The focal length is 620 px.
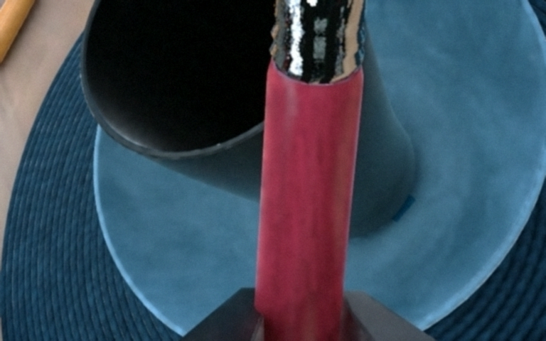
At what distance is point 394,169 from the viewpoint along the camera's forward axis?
0.748 ft

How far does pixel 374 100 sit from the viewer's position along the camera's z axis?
180 mm

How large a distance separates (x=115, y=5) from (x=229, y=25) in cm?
4.5

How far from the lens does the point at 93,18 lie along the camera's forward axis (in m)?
0.175

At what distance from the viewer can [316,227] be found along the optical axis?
0.260ft

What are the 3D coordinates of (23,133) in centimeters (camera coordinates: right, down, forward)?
(-14.9, -2.2, 36.8)

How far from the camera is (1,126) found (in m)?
0.377

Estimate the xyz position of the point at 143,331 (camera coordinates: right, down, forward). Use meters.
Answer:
(-0.061, 0.076, 0.290)

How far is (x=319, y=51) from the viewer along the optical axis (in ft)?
0.206

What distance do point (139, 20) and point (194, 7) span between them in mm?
21

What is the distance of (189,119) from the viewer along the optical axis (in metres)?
0.213

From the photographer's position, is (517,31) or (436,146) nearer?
(517,31)

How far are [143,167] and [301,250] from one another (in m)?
0.195

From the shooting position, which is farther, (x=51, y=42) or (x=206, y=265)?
(x=51, y=42)

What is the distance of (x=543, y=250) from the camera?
0.769 ft

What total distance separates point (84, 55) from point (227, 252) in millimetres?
128

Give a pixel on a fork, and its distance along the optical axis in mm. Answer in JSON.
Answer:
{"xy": [330, 36], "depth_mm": 62}

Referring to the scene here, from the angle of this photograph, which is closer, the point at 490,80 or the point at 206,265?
the point at 490,80
